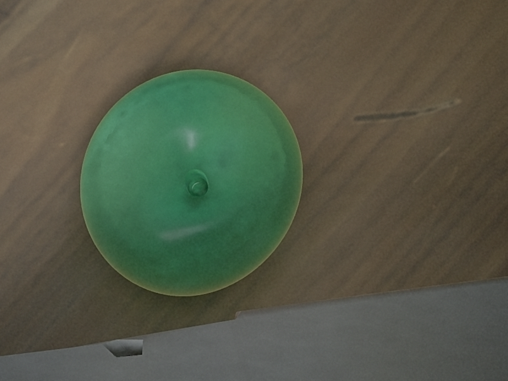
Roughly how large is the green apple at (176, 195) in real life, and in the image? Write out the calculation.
Real span ≈ 7.2 cm
Edge pixels: (109, 263), (272, 100)
Span in the image = √((272 - 109)² + (263 - 100)²) = 231 px
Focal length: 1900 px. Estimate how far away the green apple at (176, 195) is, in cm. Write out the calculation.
Distance = focal length × real span / span in the image = 1900 × 7.2 / 231 = 59.2 cm
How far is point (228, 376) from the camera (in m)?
0.324
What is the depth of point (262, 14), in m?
0.669
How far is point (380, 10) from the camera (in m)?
0.671
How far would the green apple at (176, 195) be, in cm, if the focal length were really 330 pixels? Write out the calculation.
Distance = focal length × real span / span in the image = 330 × 7.2 / 231 = 10.3 cm
